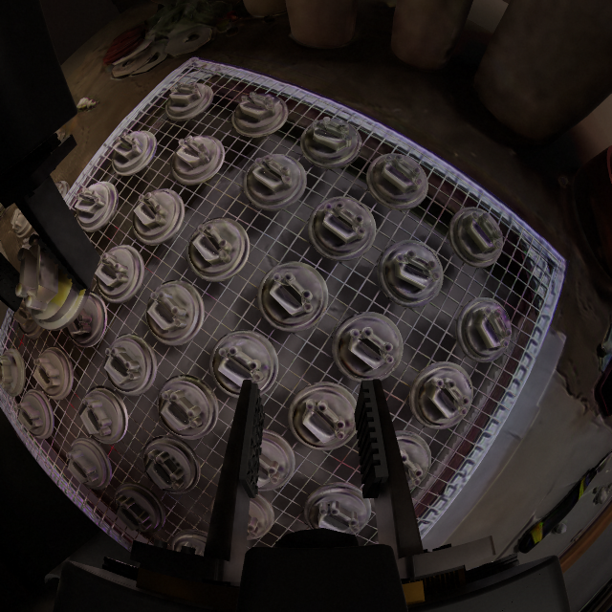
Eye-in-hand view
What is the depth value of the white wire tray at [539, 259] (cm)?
I'd estimate 27.3 cm.
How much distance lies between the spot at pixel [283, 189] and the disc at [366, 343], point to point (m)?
Best guess: 0.169 m.
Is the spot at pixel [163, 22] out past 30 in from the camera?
no
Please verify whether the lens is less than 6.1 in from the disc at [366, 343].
no
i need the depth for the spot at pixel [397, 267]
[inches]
Somewhere near 10.3 in.
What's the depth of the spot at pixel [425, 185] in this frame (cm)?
27.3 cm or so.
